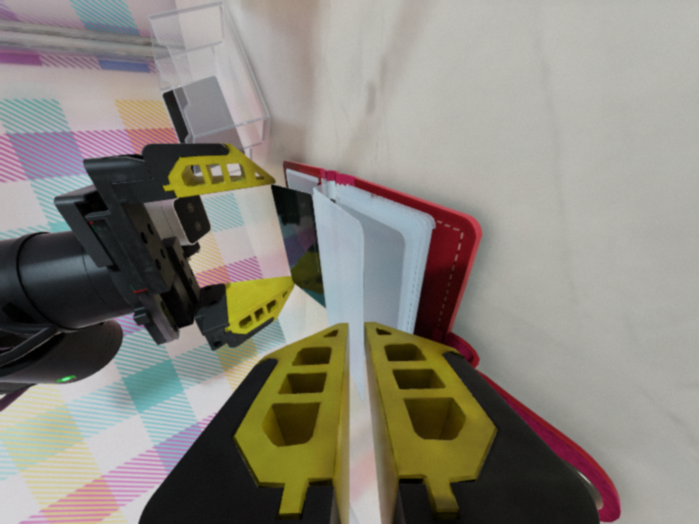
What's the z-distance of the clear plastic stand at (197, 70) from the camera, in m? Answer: 0.162 m
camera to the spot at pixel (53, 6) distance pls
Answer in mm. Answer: 401 mm
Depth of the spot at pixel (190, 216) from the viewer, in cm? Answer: 19.9 cm
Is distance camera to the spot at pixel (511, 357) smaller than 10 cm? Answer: yep
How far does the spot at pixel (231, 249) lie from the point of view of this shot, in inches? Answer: 22.9 in
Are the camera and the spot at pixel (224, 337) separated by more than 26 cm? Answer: nope
